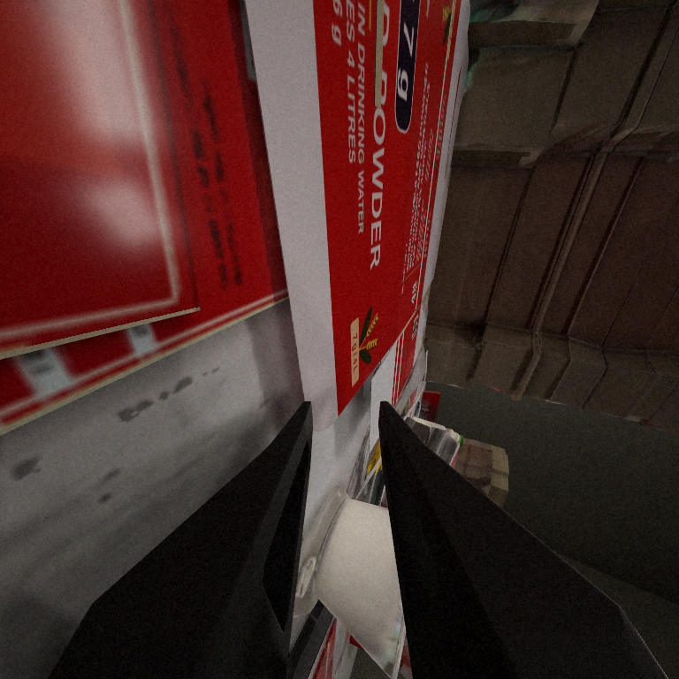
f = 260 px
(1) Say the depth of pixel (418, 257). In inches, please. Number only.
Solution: 8.4
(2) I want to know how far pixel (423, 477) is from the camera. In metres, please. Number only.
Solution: 0.059
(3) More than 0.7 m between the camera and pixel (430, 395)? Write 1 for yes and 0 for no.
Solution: 1
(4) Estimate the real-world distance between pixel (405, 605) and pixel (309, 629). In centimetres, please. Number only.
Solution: 23.6
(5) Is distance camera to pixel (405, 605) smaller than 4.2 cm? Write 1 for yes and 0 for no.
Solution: 0
